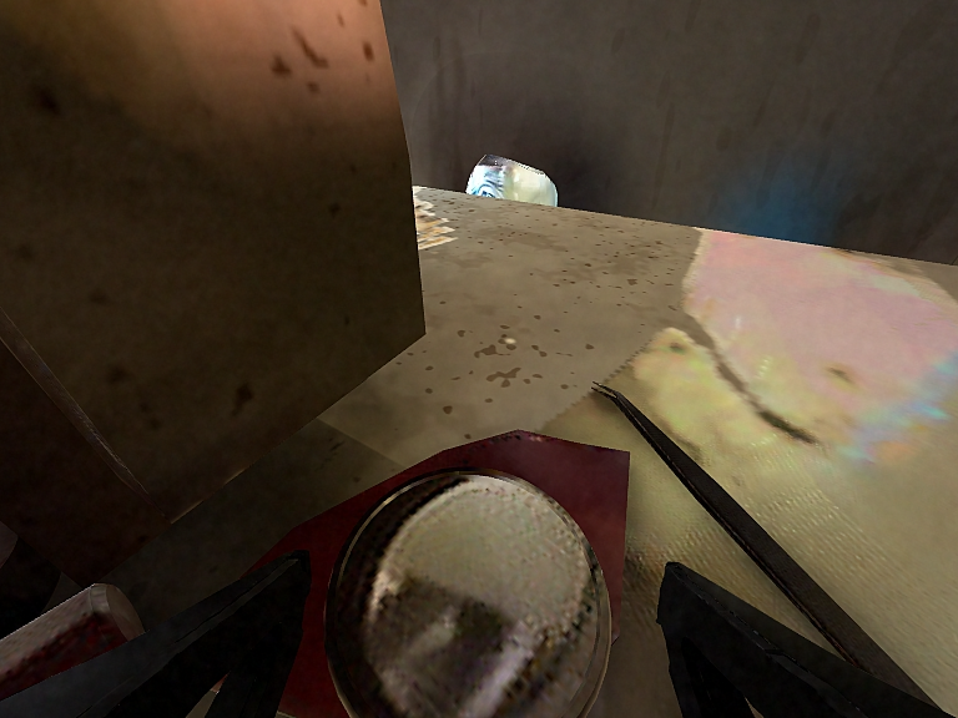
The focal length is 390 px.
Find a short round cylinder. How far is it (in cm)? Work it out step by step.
Location: (474, 567)
Edges: (326, 592), (607, 592)
Apparent size = 607 - 326 = 281 px
Actual size ≈ 5.8 cm
Depth = focal length × actual size / apparent size = 390 × 5.8 / 281 = 8.0 cm
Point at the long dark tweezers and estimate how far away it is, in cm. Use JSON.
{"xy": [783, 566], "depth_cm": 11.0}
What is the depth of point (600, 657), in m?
0.072
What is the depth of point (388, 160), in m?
0.099
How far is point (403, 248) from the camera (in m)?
0.113
